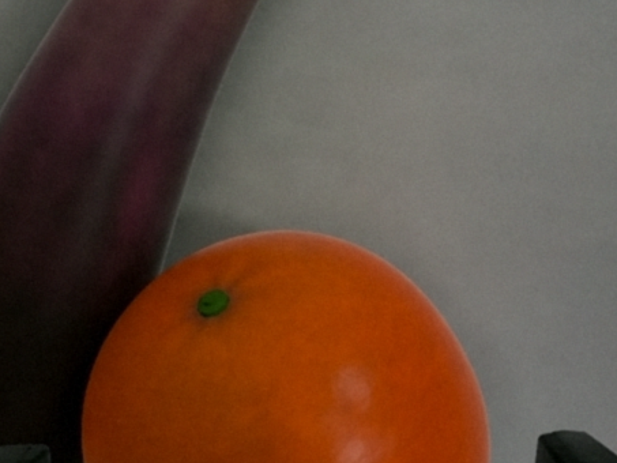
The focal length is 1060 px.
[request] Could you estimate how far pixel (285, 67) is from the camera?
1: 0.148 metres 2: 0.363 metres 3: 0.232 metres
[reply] 3
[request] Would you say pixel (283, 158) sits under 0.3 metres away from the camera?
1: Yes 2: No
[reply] 1
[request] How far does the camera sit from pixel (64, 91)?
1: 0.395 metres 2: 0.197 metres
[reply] 2
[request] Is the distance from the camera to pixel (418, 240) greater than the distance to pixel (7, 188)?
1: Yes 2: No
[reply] 1
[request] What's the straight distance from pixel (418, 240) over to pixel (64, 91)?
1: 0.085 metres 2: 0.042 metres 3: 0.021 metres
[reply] 1
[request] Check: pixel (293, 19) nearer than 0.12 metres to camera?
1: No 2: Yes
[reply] 1
